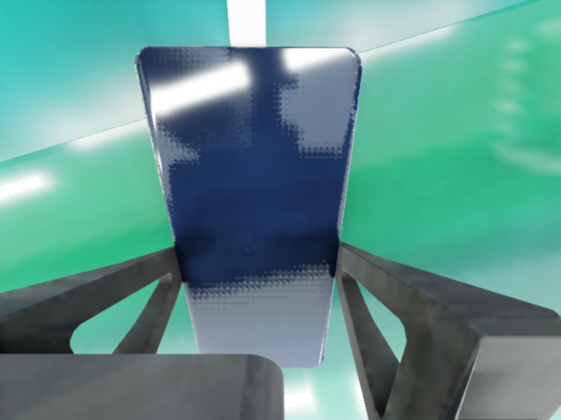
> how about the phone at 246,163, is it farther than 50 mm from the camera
yes
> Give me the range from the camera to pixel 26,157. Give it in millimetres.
The camera is 134 mm from pixel 26,157.
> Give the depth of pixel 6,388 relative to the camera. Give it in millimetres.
About 33 mm from the camera.
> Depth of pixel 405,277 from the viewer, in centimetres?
It's 5.8 cm away.
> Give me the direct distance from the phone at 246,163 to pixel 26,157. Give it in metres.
Looks like 0.140 m.
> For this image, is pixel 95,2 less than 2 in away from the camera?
no
